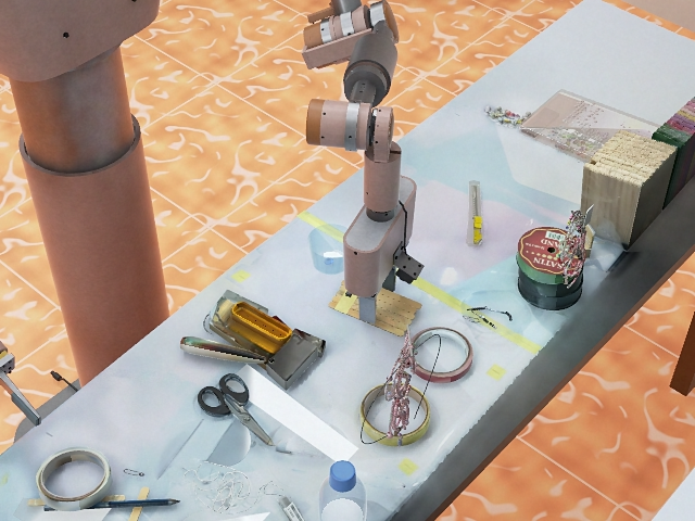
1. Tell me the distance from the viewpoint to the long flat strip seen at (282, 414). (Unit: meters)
Approx. 1.40 m
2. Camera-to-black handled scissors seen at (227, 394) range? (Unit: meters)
Approx. 1.41 m
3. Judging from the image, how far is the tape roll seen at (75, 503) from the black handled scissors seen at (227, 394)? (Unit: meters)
Approx. 0.23 m
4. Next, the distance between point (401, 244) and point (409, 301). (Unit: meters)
Approx. 0.12 m
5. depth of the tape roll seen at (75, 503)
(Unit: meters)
Approx. 1.29 m
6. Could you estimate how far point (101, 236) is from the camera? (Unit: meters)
Approx. 1.70 m
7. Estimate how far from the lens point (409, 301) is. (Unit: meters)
Approx. 1.52 m
